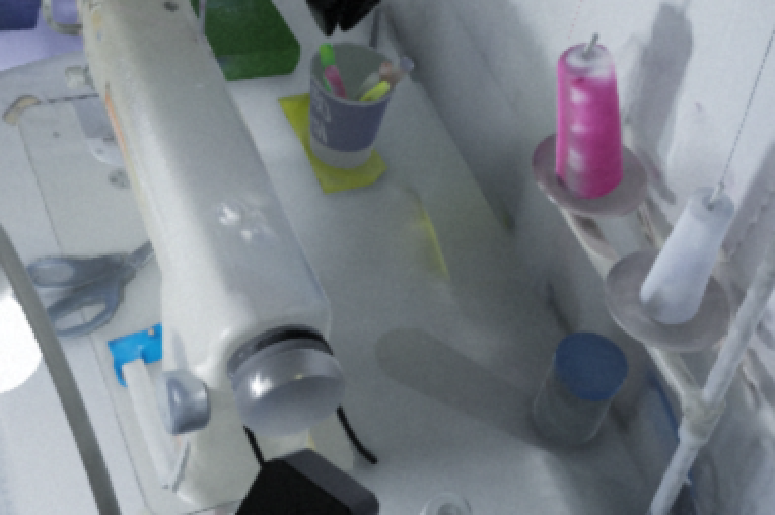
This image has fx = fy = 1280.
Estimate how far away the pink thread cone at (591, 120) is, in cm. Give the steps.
True size ≈ 4.7 cm
Edge pixels: (558, 120), (620, 120)
Apparent size = 620 − 558 = 62 px
Depth = focal length × true size ÷ apparent size = 1280 × 4.7 ÷ 62 = 97.0 cm
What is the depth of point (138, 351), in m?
1.080
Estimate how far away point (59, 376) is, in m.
0.610
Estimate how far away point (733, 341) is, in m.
0.867
